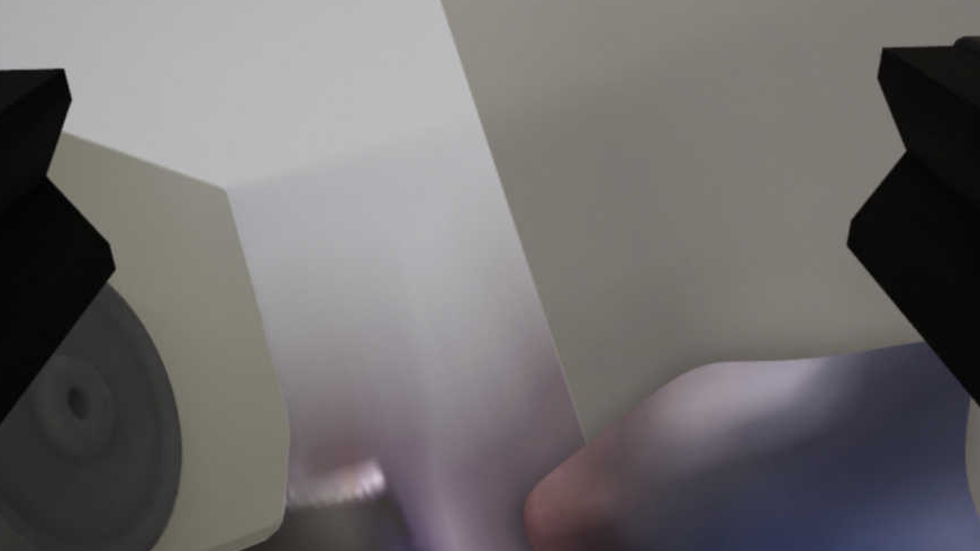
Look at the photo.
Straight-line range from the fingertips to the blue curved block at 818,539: 25.5 cm.
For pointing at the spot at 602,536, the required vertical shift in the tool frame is down.
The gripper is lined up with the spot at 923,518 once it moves 15.0 cm right and 18.6 cm down.
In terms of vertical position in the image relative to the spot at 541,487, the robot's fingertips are further up.
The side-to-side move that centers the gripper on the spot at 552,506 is 2.5 cm right.
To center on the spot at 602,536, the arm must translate right.
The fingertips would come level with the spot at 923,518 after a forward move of 12.4 cm.
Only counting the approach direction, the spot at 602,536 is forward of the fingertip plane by 14.3 cm.
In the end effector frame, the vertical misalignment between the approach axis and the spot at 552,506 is 20.4 cm down.
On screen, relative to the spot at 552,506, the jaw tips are higher.
